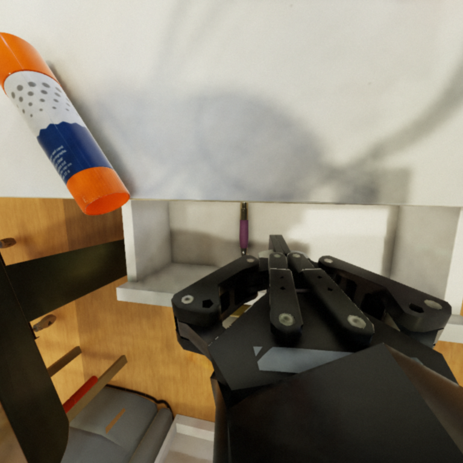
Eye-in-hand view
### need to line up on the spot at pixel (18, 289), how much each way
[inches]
16.1 inches to the left / 5.3 inches down.

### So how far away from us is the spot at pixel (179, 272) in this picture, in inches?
9.9 inches.

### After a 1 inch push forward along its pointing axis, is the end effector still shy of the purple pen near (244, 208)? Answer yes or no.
Yes.

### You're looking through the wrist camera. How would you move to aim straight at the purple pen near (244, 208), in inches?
1.1 inches to the left / 0.5 inches up.

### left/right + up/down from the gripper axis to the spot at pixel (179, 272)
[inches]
4.5 inches to the left / 2.7 inches down.

